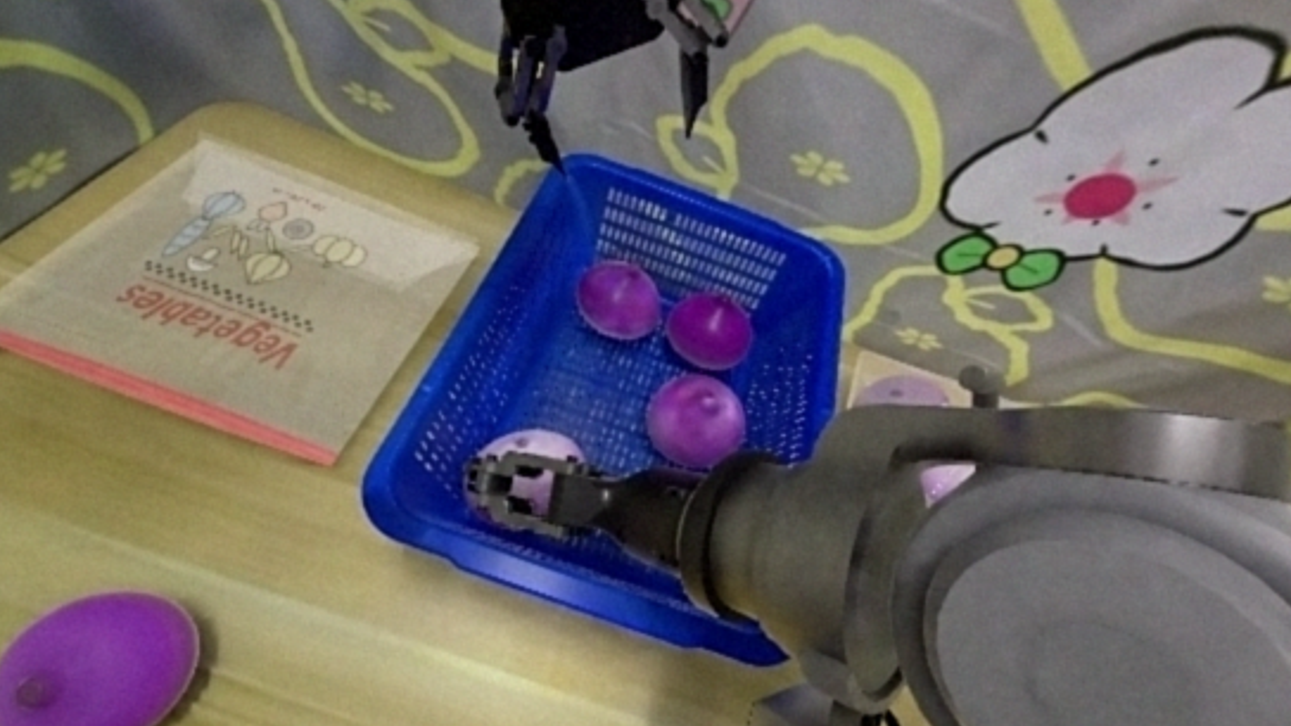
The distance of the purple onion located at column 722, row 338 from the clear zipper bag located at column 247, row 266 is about 0.395 m.
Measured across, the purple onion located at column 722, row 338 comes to 0.075 m.
